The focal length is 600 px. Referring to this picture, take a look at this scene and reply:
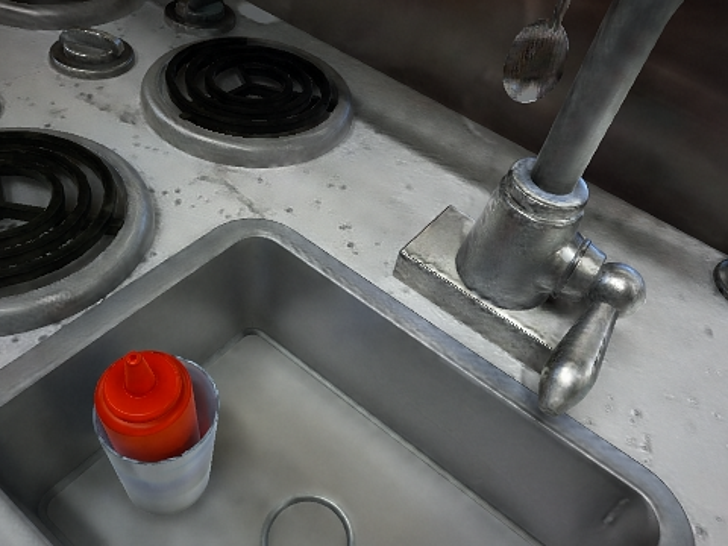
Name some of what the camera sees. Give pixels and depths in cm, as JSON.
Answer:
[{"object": "tap lever", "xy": [560, 387], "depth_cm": 23.6}, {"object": "stove knob", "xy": [87, 46], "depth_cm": 37.5}, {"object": "faucet", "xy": [639, 23], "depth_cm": 19.3}, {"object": "measuring spoon", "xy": [530, 52], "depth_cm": 31.1}]

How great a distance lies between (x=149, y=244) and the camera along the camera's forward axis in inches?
11.33

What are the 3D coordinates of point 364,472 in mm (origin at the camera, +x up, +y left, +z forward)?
(-100, 0, 299)

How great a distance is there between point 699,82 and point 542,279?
0.517 ft

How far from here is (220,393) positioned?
0.314 metres

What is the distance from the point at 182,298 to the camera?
0.283 metres

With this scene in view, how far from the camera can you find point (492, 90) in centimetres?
39.5

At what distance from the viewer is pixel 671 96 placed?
0.334 m

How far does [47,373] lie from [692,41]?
34.6cm

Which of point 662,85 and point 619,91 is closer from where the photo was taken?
point 619,91

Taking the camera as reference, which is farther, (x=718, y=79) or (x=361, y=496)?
(x=718, y=79)

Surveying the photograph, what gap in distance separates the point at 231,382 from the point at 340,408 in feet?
0.199

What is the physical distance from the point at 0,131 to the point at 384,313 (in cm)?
21.6

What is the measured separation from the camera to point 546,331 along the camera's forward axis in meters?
0.272

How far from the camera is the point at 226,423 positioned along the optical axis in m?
0.303

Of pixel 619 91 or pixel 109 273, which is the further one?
pixel 109 273

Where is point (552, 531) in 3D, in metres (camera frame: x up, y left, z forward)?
(-0.121, -0.088, 0.282)

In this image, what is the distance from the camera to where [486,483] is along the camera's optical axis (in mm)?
294
